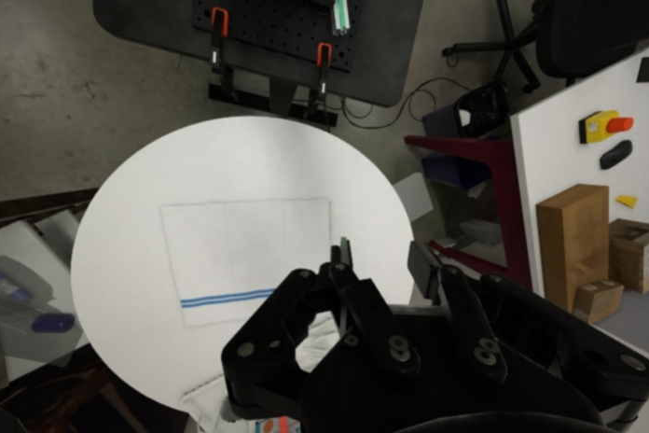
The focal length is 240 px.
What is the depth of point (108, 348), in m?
0.62
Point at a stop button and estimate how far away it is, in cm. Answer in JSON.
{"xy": [597, 132], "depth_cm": 72.0}
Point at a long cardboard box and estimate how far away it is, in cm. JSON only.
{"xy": [572, 265], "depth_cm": 79.7}
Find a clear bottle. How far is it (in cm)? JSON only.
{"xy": [26, 320], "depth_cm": 62.5}
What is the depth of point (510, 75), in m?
1.40
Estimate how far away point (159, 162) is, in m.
0.54
